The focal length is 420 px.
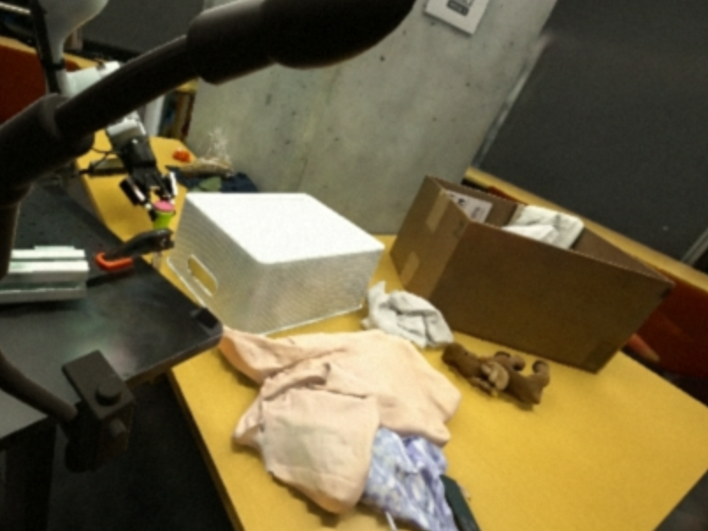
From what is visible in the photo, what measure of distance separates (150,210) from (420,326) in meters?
0.635

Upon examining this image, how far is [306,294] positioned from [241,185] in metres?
0.545

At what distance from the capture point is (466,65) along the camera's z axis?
1310 millimetres

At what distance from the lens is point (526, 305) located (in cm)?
107.2

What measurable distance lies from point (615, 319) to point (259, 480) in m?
0.912

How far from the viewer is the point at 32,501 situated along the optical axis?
676mm

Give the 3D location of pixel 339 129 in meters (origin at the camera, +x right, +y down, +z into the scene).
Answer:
(-0.057, -0.363, 1.123)

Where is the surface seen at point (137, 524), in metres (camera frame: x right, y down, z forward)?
(-0.594, 0.702, 1.050)

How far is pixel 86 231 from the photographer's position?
0.499 m

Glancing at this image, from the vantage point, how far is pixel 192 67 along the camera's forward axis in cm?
11.8

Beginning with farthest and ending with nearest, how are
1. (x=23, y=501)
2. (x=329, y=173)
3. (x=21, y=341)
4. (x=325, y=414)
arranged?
(x=329, y=173), (x=23, y=501), (x=325, y=414), (x=21, y=341)

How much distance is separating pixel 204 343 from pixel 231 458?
182mm

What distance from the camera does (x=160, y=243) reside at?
512mm

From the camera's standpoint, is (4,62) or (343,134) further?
(4,62)

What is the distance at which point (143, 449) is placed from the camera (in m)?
1.225

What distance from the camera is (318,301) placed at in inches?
33.45

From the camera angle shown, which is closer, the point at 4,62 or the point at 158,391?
the point at 158,391
